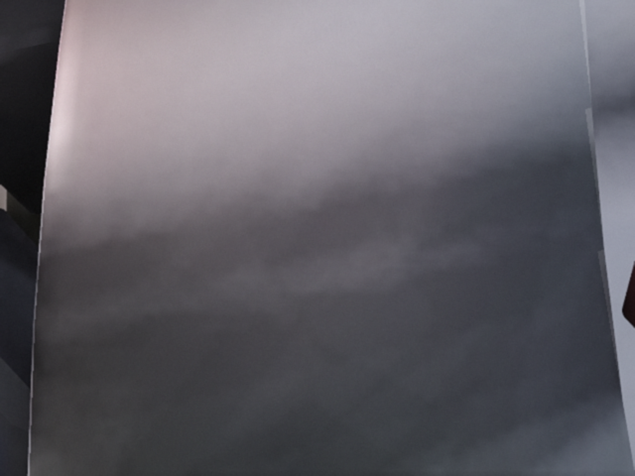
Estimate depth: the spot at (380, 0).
approximately 8.3 cm
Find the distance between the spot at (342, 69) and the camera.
approximately 8.1 cm
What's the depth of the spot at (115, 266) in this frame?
approximately 7.6 cm
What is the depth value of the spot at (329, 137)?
approximately 7.9 cm
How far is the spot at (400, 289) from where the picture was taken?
approximately 7.5 cm
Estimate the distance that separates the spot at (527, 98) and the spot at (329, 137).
approximately 2.8 cm
